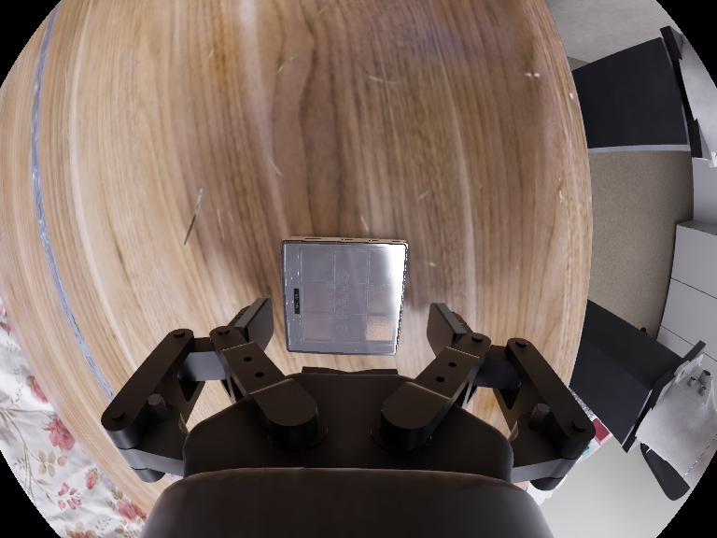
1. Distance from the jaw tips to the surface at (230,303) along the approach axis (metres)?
About 0.013 metres.
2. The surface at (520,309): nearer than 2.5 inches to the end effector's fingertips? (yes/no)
no
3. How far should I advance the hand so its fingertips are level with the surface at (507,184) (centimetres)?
Approx. 1.4 centimetres.
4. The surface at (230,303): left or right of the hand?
Left for the surface at (230,303).
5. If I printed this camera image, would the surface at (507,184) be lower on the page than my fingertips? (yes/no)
No.
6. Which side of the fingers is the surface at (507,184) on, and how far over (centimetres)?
9.5 centimetres right, approximately.
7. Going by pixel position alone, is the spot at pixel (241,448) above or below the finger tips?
The spot at pixel (241,448) appears below the finger tips in the picture.
